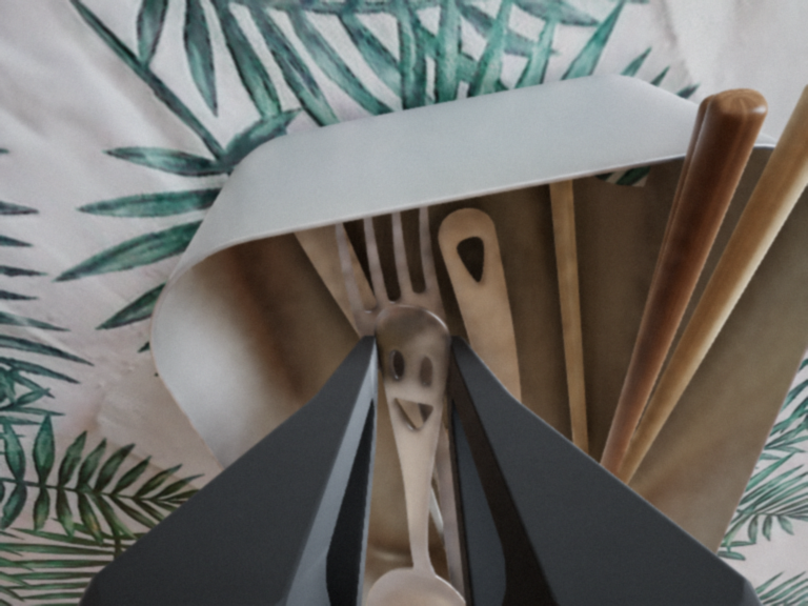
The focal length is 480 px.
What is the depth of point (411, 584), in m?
0.18
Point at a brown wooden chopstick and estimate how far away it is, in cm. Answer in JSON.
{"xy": [690, 230], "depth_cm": 6.7}
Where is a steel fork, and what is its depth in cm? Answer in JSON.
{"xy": [359, 312], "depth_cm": 14.1}
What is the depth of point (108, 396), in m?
0.17
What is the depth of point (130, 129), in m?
0.12
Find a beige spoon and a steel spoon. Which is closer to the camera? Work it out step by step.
Beige spoon: pixel (478, 297), depth ≈ 13.4 cm
Steel spoon: pixel (408, 584), depth ≈ 18.5 cm
Compare the depths: 13.4 < 18.5
Closer to the camera: beige spoon
